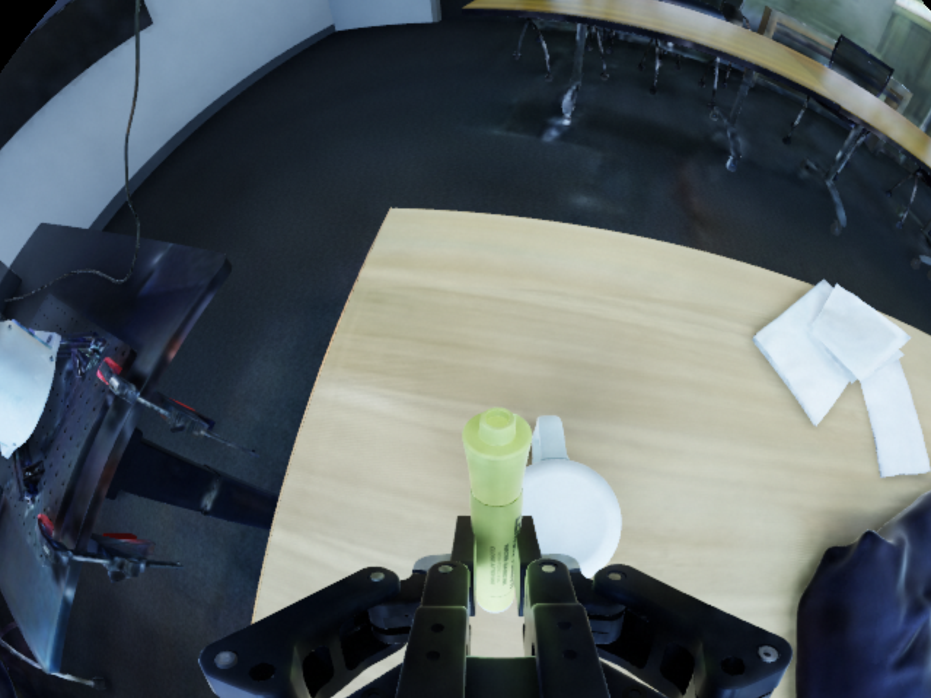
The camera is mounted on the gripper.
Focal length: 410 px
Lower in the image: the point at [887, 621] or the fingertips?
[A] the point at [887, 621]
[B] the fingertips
A

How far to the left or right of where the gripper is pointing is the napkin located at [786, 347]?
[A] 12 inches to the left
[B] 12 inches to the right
B

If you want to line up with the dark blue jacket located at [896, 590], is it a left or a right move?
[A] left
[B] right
B

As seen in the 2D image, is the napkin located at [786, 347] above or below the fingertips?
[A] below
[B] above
B

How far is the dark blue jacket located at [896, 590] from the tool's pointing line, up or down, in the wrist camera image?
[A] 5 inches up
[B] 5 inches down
B

